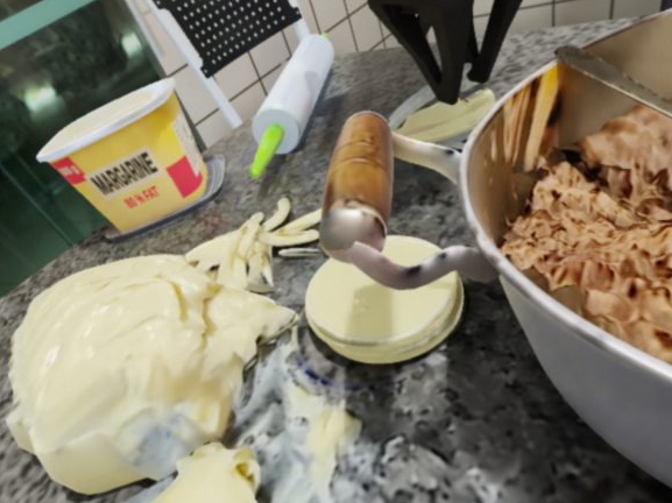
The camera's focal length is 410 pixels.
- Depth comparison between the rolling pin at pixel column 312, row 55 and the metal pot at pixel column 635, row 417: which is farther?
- The rolling pin.
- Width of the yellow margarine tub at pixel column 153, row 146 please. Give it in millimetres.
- About 120 mm across.
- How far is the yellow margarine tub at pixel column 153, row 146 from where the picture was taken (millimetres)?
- 360 mm.
